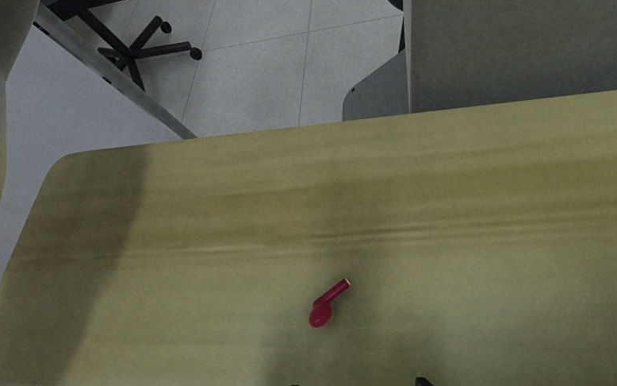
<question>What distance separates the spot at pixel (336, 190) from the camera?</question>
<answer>7.8 inches</answer>
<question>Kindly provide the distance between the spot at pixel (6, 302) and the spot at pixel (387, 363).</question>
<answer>12.0 inches</answer>
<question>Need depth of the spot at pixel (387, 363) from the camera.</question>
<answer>5.6 inches</answer>
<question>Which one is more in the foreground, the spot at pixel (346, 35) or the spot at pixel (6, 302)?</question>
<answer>the spot at pixel (6, 302)</answer>
